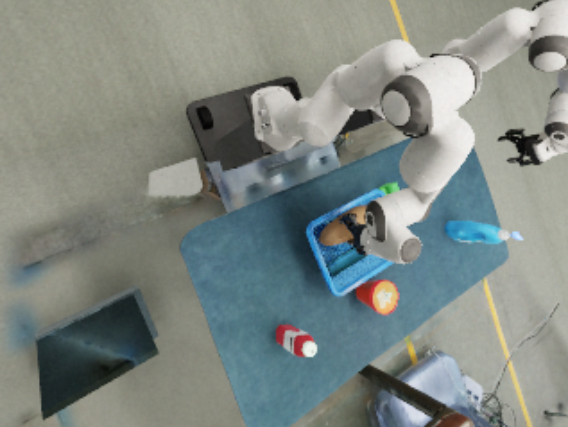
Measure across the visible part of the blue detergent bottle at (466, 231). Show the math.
True span ≈ 20.7 cm
Opposite edges: (444, 230), (497, 233)
Span in pixels = √((497 − 444)² + (233 − 230)²) = 53 px
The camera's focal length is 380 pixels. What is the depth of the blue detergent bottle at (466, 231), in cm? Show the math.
Depth = focal length × true span / span in pixels = 380 × 20.7 / 53 = 148.4 cm
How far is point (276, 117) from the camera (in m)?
1.203
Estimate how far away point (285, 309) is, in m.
1.274
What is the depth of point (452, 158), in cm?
73.2
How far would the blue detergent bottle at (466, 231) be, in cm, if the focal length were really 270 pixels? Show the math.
Depth = focal length × true span / span in pixels = 270 × 20.7 / 53 = 105.5 cm
